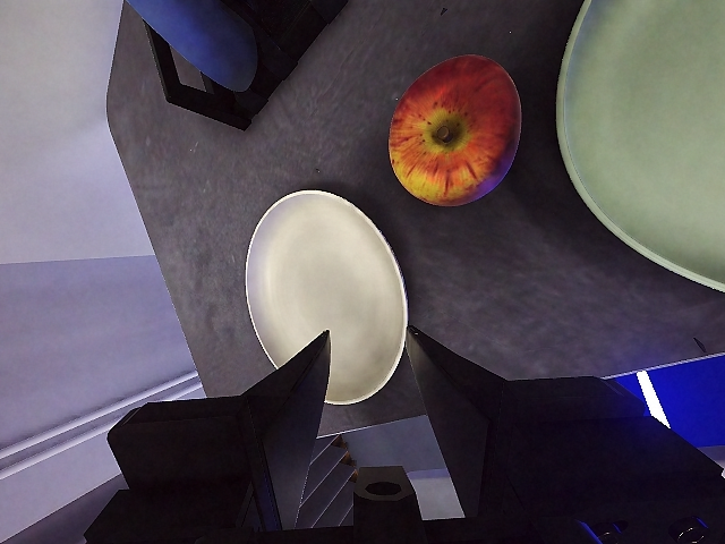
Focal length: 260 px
[request] How far away from the viewer does the red apple at column 448, row 136 sit?
[reply] 122 mm.
[request] Please estimate how far the red apple at column 448, row 136 lies from the surface at column 406, row 217.
[reply] 84 mm.
[request] The surface at column 677, row 170 and the surface at column 406, row 217: which of them is farther from the lens?
[reply] The surface at column 406, row 217.
[request] depth from camera for the surface at column 282, row 194
[reply] 280 mm.
[request] Tell me the distance between the surface at column 201, row 326 and the surface at column 665, row 137.
[reply] 541 mm.
[request] Hey, which is nearer the camera, the surface at column 619, row 217 or the surface at column 201, row 326?
[reply] The surface at column 619, row 217.
[request] Tell me how far into the scene the surface at column 665, row 137 sits, measured from the camera.
[reply] 122 mm.
[request] does the surface at column 553, row 231 exceed 290 mm in distance from the camera
[reply] No.
